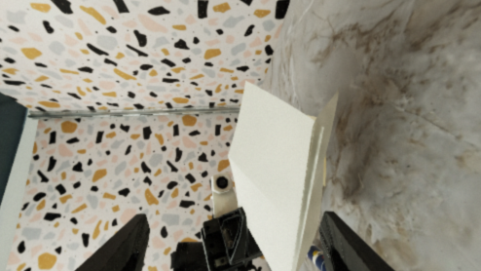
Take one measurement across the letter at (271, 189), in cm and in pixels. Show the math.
Actual size ≈ 10.6 cm
Opposite edges: (234, 184), (322, 197)
Apparent size = √((322 - 234)² + (197 - 184)²) = 89 px
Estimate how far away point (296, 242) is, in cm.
17.3
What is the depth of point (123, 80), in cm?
75.7
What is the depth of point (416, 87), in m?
0.184
